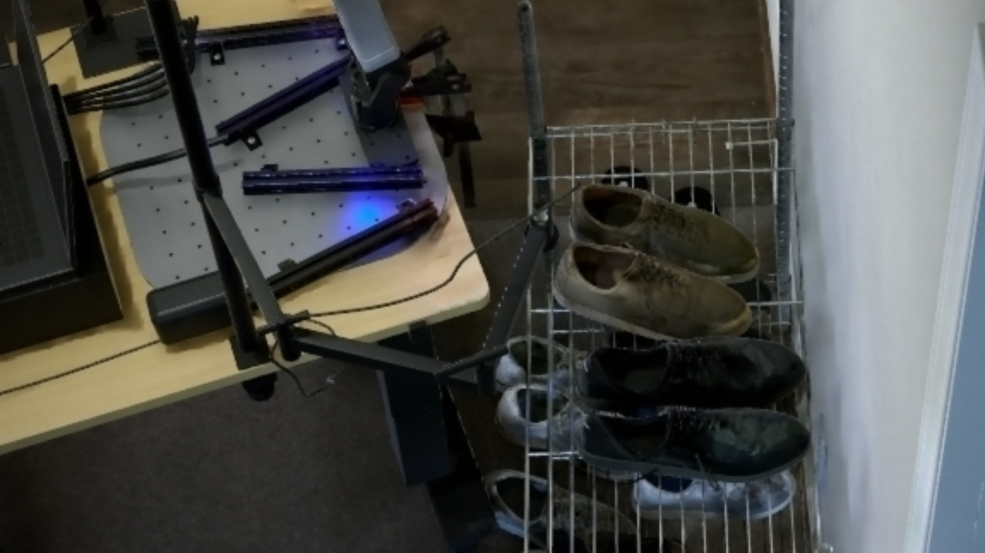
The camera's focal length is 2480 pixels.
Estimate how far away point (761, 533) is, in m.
4.040
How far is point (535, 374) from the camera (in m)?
4.189
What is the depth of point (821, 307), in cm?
373.4
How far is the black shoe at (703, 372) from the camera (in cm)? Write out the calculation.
True size ≈ 32.2 cm
Endpoints: (577, 376), (806, 370)
Size in pixels = √((806 − 577)² + (376 − 370)²) = 229 px
Depth = focal length × true size ÷ size in pixels = 2480 × 32.2 ÷ 229 = 348.7 cm
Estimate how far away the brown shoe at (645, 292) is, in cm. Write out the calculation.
True size ≈ 28.4 cm
Endpoints: (560, 264), (748, 327)
Size in pixels = √((748 − 560)² + (327 − 264)²) = 198 px
Depth = focal length × true size ÷ size in pixels = 2480 × 28.4 ÷ 198 = 355.7 cm
